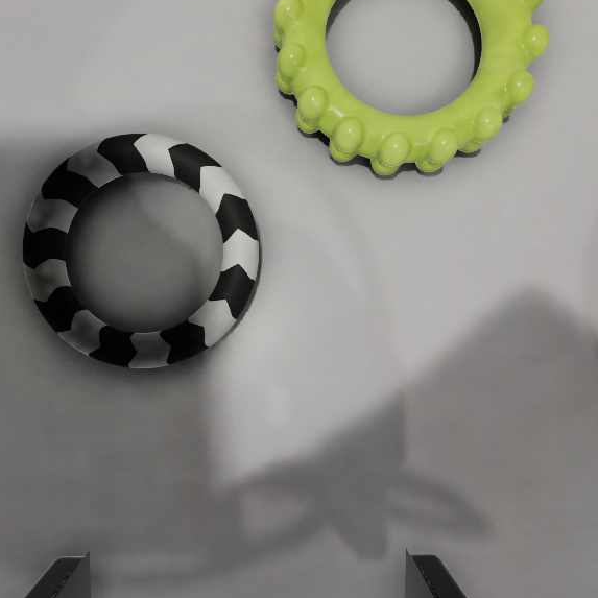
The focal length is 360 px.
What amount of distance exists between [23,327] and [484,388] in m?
0.13

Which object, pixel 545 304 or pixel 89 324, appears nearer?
pixel 89 324

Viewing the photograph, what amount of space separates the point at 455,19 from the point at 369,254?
0.226 feet

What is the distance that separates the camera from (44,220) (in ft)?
0.28

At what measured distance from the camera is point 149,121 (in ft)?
0.33

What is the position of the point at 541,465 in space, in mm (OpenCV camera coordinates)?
(65, 46, 103)

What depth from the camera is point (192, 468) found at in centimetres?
9.4

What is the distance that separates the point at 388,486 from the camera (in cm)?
9.9

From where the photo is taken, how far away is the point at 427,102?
0.350 ft

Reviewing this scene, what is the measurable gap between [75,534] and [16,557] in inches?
0.69

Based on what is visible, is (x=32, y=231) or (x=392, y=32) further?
(x=392, y=32)

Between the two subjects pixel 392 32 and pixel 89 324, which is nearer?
pixel 89 324

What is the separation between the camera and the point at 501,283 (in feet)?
0.35

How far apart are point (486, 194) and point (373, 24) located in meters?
0.06

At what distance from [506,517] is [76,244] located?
14.0cm

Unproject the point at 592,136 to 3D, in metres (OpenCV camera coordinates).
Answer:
(0.079, -0.044, 0.110)

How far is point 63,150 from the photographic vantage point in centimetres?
9.6

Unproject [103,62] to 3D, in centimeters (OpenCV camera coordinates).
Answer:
(-5.5, -6.5, 9.9)

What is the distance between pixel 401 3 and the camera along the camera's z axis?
0.353ft

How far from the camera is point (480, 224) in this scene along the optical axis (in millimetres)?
106

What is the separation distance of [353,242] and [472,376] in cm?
4.9
